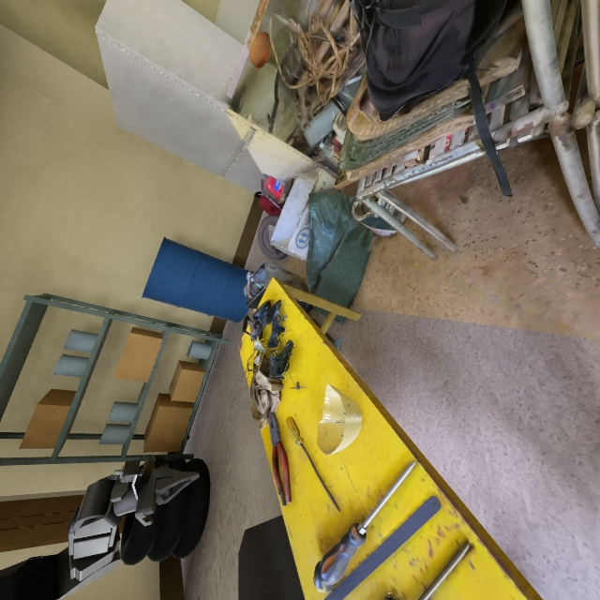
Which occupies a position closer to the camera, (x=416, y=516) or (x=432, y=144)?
(x=416, y=516)

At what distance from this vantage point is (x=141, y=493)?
46.6 cm

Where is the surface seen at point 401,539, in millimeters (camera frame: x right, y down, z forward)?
(132, 311, 318)

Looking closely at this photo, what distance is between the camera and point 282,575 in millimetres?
753

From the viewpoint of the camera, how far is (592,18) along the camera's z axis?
27.3 centimetres

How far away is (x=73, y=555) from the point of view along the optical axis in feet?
1.680

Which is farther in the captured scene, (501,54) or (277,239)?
(277,239)

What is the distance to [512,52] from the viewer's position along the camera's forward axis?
13.66 inches

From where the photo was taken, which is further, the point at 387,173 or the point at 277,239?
the point at 277,239

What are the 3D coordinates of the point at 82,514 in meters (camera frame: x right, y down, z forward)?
(-0.394, 0.388, 0.443)

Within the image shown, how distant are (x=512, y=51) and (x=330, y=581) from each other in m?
0.804

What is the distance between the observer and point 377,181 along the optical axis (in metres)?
0.648

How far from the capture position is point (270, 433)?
612 mm

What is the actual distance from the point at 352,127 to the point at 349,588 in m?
0.858

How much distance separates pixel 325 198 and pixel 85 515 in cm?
138.5

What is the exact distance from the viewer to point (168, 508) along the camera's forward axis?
1661mm

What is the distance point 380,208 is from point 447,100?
12.41 inches
